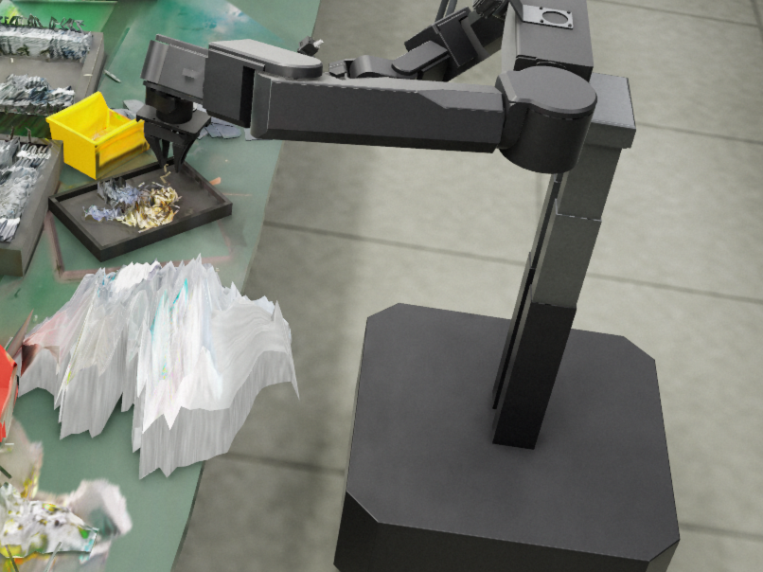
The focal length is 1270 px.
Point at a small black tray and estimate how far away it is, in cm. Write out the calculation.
Position in the image: (190, 183)
Endpoints: (70, 231), (212, 183)
Size in pixels = √((212 - 70)² + (231 - 183)²) = 150 px
Physical size ≈ 24.4 cm
Depth = focal length × physical size / size in pixels = 1270 × 24.4 / 150 = 206.6 cm
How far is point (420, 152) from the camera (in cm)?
357.5
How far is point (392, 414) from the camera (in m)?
2.414
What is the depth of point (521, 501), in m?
2.288
